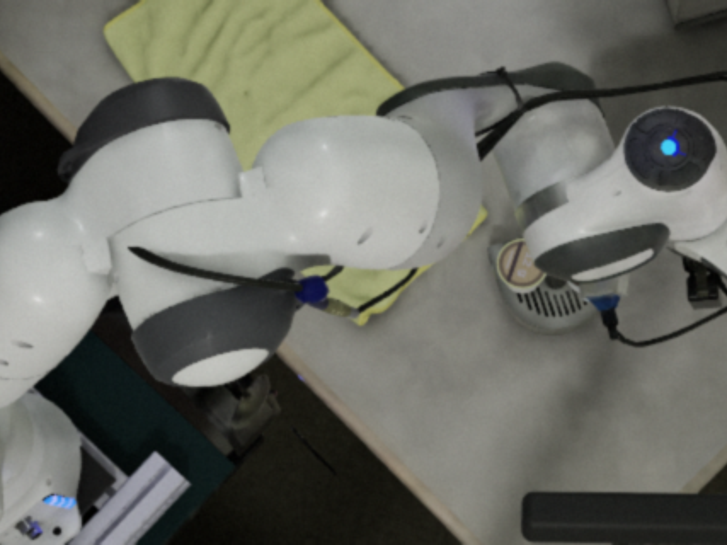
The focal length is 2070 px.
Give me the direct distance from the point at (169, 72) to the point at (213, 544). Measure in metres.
roughly 0.86 m

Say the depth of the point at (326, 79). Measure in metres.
roughly 2.05 m

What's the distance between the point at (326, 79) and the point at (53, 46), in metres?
roughly 0.28 m

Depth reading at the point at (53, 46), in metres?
roughly 2.09 m

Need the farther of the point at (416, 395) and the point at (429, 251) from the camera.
the point at (416, 395)

